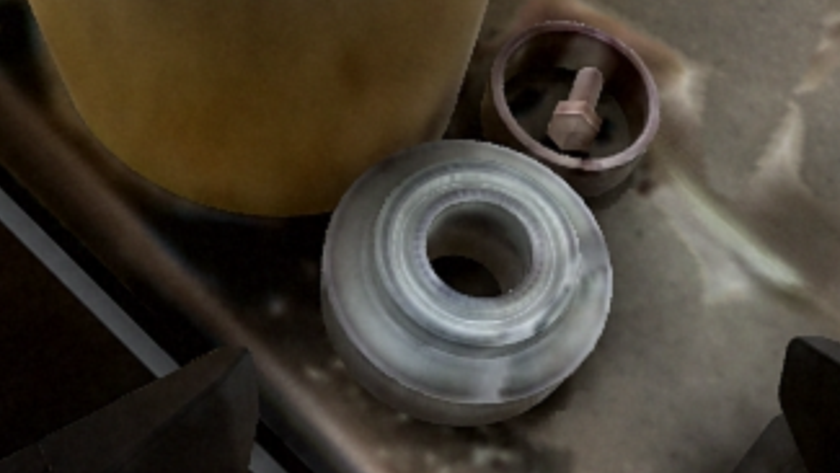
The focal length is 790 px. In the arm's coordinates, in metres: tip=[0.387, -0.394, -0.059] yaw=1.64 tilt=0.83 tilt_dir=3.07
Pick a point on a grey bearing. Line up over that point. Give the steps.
Grey bearing: at (440, 195)
Going straight down, the gripper lands at: (480, 430)
Error right in the image ~ -0.010 m
Error up in the image ~ 0.034 m
Image right, in the arm's axes = (cos(yaw), sin(yaw)) = (cos(1.64), sin(1.64)) = (-0.069, 0.998)
Image up, in the arm's axes = (-sin(yaw), cos(yaw)) = (-0.998, -0.069)
Move = error right * image right + error up * image up = -0.010 * (-0.069, 0.998) + 0.034 * (-0.998, -0.069) = (-0.033, -0.012) m
Goal = tip + move = (0.387, -0.394) + (-0.033, -0.012) = (0.354, -0.406) m
Distance to move = sqrt((-0.033)**2 + (-0.012)**2) = 0.035 m
Lined up before the move (within 0.02 m)? 0.035 >= 0.02, so no
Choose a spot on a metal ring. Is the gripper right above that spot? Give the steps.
Metal ring: at (569, 42)
Going straight down, the gripper lands at: (480, 430)
Error right in the image ~ 0.021 m
Error up in the image ~ 0.081 m
Image right, in the arm's axes = (cos(yaw), sin(yaw)) = (cos(1.64), sin(1.64)) = (-0.069, 0.998)
Image up, in the arm's axes = (-sin(yaw), cos(yaw)) = (-0.998, -0.069)
Move = error right * image right + error up * image up = 0.021 * (-0.069, 0.998) + 0.081 * (-0.998, -0.069) = (-0.082, 0.015) m
Goal = tip + move = (0.387, -0.394) + (-0.082, 0.015) = (0.305, -0.379) m
Distance to move = sqrt((-0.082)**2 + 0.015**2) = 0.083 m
Lined up (within 0.02 m)? 0.083 >= 0.02, so no
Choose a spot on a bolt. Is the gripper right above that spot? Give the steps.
Bolt: at (567, 130)
Going straight down, the gripper lands at: (480, 430)
Error right in the image ~ 0.018 m
Error up in the image ~ 0.060 m
Image right, in the arm's axes = (cos(yaw), sin(yaw)) = (cos(1.64), sin(1.64)) = (-0.069, 0.998)
Image up, in the arm's axes = (-sin(yaw), cos(yaw)) = (-0.998, -0.069)
Move = error right * image right + error up * image up = 0.018 * (-0.069, 0.998) + 0.060 * (-0.998, -0.069) = (-0.061, 0.014) m
Goal = tip + move = (0.387, -0.394) + (-0.061, 0.014) = (0.326, -0.380) m
Distance to move = sqrt((-0.061)**2 + 0.014**2) = 0.063 m
Lined up (within 0.02 m)? 0.063 >= 0.02, so no
